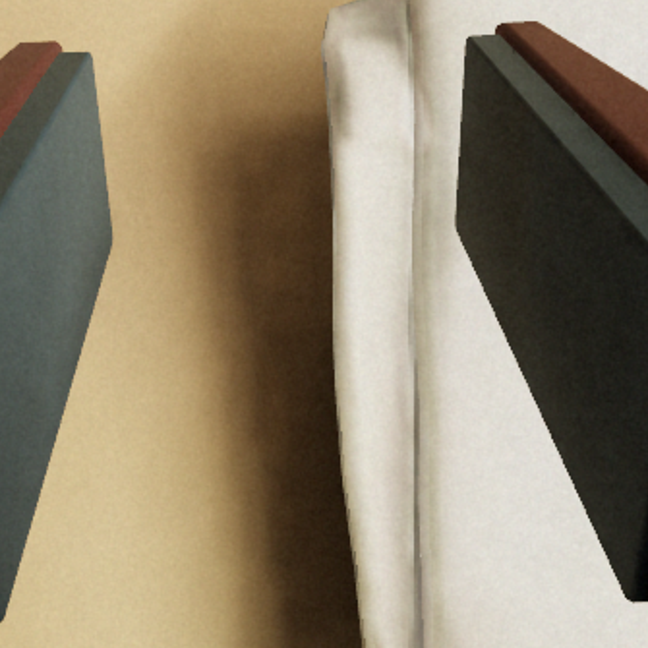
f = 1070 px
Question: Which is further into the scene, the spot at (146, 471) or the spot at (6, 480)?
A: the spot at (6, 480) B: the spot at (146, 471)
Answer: B

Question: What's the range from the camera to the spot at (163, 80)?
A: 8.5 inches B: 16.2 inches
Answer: A

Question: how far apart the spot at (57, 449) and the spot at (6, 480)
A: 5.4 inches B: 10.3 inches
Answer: A

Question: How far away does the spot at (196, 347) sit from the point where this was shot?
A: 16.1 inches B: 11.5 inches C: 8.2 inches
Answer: C

